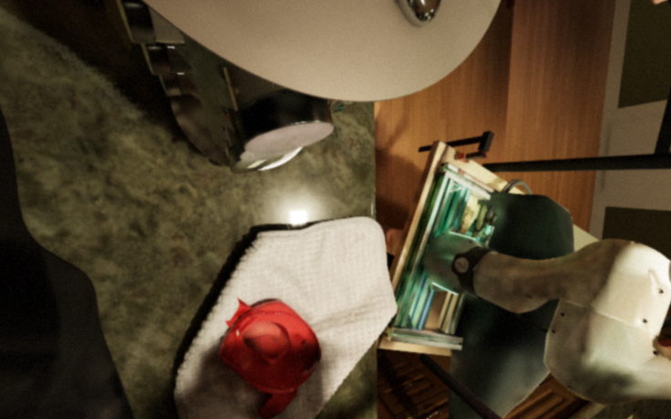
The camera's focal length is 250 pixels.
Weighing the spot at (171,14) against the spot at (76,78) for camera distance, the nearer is the spot at (171,14).
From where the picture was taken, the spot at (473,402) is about 25.5 inches away.
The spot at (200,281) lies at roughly 15.1 inches from the camera.
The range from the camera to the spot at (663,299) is 13.8 inches.
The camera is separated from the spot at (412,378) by 50.5 inches.
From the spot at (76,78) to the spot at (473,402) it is 39.2 inches.
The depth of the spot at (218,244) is 15.3 inches.
